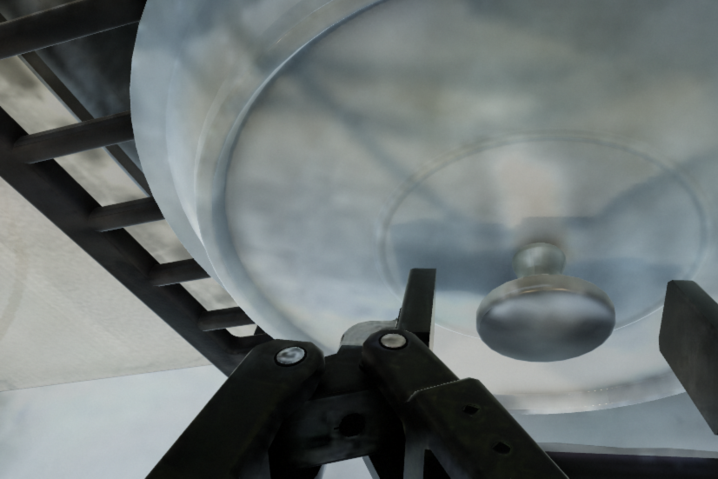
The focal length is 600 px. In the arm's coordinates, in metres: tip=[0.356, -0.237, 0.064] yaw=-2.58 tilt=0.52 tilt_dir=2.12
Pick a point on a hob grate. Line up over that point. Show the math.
Hob grate: pixel (142, 274)
Going straight down, the gripper lands at: (542, 253)
Offset right in the picture ≈ -0.149 m
Offset up in the picture ≈ -0.060 m
Picture right, in the arm's axes = (cos(yaw), sin(yaw)) = (cos(-2.58), sin(-2.58)) = (-0.846, -0.533)
Picture up, in the arm's axes = (-sin(yaw), cos(yaw)) = (0.533, -0.846)
Move = offset right * picture right + offset up * picture up = -0.149 * (-0.846, -0.533) + (-0.060) * (0.533, -0.846) = (0.094, 0.130) m
Goal = tip + move = (0.356, -0.237) + (0.094, 0.130) = (0.450, -0.107) m
Distance to move = sqrt(0.094^2 + 0.130^2) = 0.160 m
Already lined up (within 0.02 m)? 0.160 >= 0.02, so no
